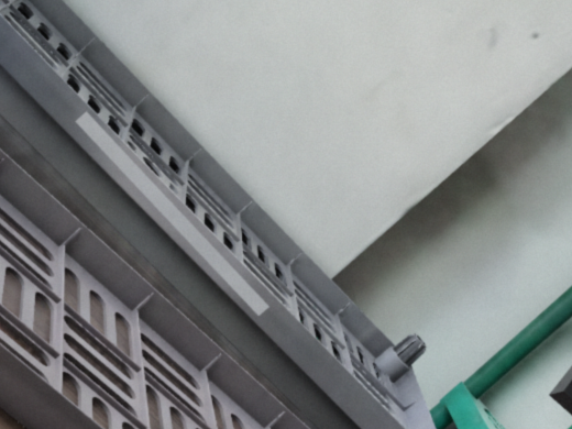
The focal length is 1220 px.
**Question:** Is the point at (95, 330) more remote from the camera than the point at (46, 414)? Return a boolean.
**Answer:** True

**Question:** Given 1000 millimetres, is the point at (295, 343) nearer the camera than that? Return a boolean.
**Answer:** True

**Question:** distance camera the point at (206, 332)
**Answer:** Approx. 803 millimetres.

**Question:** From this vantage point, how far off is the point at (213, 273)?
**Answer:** Approx. 745 millimetres.

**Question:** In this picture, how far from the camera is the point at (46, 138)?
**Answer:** Approx. 721 millimetres.

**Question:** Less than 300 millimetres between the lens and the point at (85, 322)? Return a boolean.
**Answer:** False

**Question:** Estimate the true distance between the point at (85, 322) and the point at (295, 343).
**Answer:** Approx. 180 millimetres.

